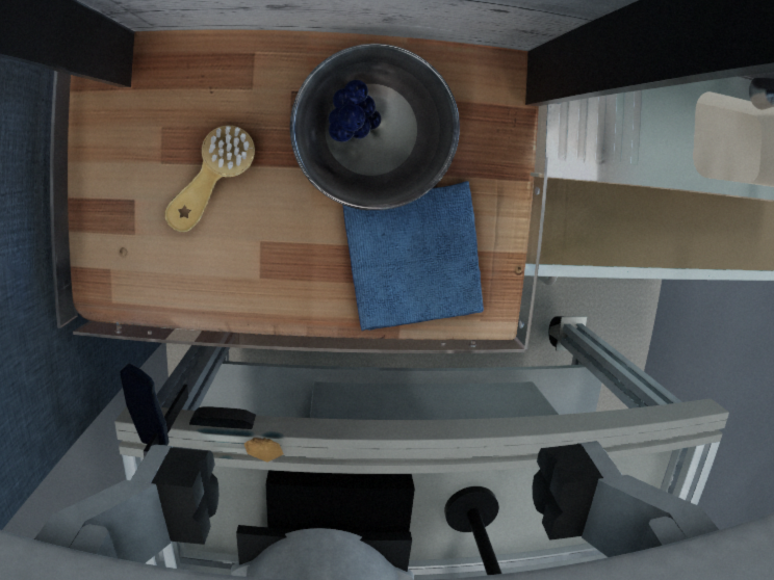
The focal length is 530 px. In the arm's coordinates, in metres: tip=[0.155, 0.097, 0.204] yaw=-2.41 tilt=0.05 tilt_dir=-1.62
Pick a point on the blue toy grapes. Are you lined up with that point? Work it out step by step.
Blue toy grapes: at (360, 108)
Spot straight below the gripper: (351, 245)
Offset right in the image ≈ 0.006 m
Offset up in the image ≈ 0.104 m
Image right, in the arm's axes = (cos(yaw), sin(yaw)) = (cos(-2.41), sin(-2.41)) = (-0.744, -0.668)
Image up, in the arm's axes = (-sin(yaw), cos(yaw)) = (0.668, -0.744)
Move = offset right · image right + offset up · image up = 0.006 · (-0.744, -0.668) + 0.104 · (0.668, -0.744) = (0.065, -0.081) m
New position = tip + move = (0.155, 0.097) + (0.065, -0.081) = (0.220, 0.016) m
Length of the move = √(0.065² + (-0.081)²) = 0.104 m
Lined up (within 0.02 m)? 0.104 ≥ 0.02, so no
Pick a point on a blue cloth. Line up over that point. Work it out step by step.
Blue cloth: at (430, 278)
Spot straight below the gripper: (351, 245)
Offset right in the image ≈ 0.062 m
Offset up in the image ≈ -0.026 m
Image right, in the arm's axes = (cos(yaw), sin(yaw)) = (cos(-2.41), sin(-2.41)) = (-0.744, -0.668)
Image up, in the arm's axes = (-sin(yaw), cos(yaw)) = (0.668, -0.744)
Move = offset right · image right + offset up · image up = 0.062 · (-0.744, -0.668) + (-0.026) · (0.668, -0.744) = (-0.063, -0.022) m
New position = tip + move = (0.155, 0.097) + (-0.063, -0.022) = (0.092, 0.075) m
Length of the move = √((-0.063)² + (-0.022)²) = 0.067 m
Lined up before the move (within 0.02 m)? 0.067 ≥ 0.02, so no
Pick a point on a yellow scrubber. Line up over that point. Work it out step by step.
Yellow scrubber: at (235, 155)
Spot straight below the gripper: (351, 245)
Offset right in the image ≈ -0.087 m
Offset up in the image ≈ 0.072 m
Image right, in the arm's axes = (cos(yaw), sin(yaw)) = (cos(-2.41), sin(-2.41)) = (-0.744, -0.668)
Image up, in the arm's axes = (-sin(yaw), cos(yaw)) = (0.668, -0.744)
Move = offset right · image right + offset up · image up = -0.087 · (-0.744, -0.668) + 0.072 · (0.668, -0.744) = (0.113, 0.005) m
New position = tip + move = (0.155, 0.097) + (0.113, 0.005) = (0.268, 0.102) m
Length of the move = √(0.113² + 0.005²) = 0.113 m
Lined up before the move (within 0.02 m)? 0.113 ≥ 0.02, so no
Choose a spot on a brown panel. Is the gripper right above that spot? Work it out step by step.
Brown panel: at (550, 273)
Spot straight below the gripper: (351, 245)
Offset right in the image ≈ 0.202 m
Offset up in the image ≈ -0.047 m
Image right, in the arm's axes = (cos(yaw), sin(yaw)) = (cos(-2.41), sin(-2.41)) = (-0.744, -0.668)
Image up, in the arm's axes = (-sin(yaw), cos(yaw)) = (0.668, -0.744)
Move = offset right · image right + offset up · image up = 0.202 · (-0.744, -0.668) + (-0.047) · (0.668, -0.744) = (-0.182, -0.100) m
New position = tip + move = (0.155, 0.097) + (-0.182, -0.100) = (-0.027, -0.003) m
Length of the move = √((-0.182)² + (-0.100)²) = 0.208 m
Lined up (within 0.02 m)? 0.208 ≥ 0.02, so no
